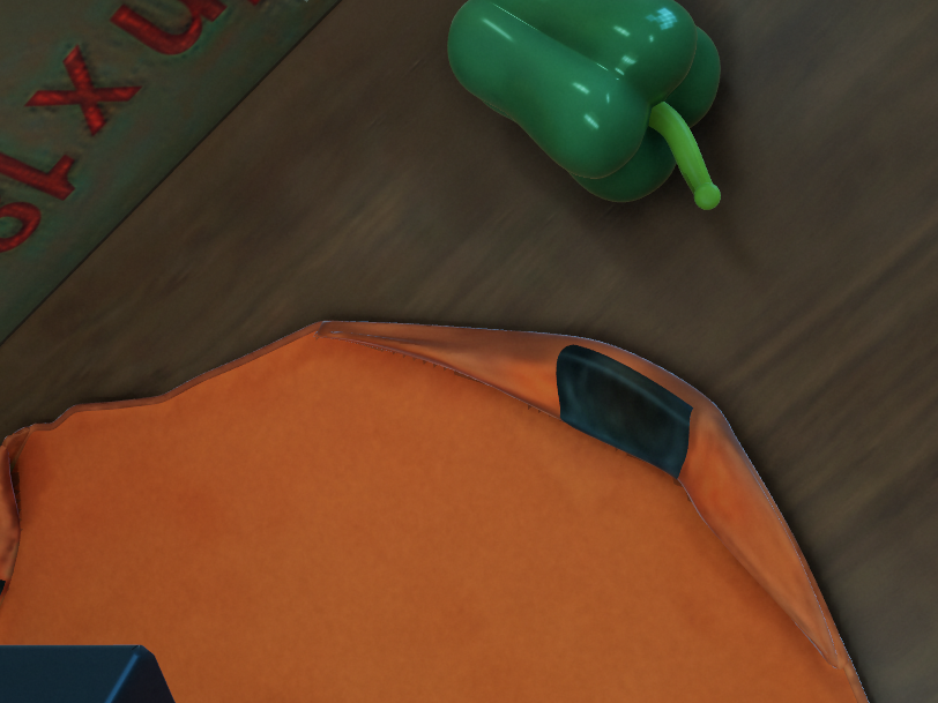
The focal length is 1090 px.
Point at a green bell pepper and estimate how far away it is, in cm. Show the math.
Pixel: (613, 85)
Edge pixels: (451, 22), (697, 123)
Span in the image = √((697 - 451)² + (123 - 22)²) = 266 px
Real span ≈ 6.1 cm
Depth = focal length × real span / span in the image = 1090 × 6.1 / 266 = 25.0 cm
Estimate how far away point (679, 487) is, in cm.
26.2
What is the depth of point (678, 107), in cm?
25.1
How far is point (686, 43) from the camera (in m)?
0.23
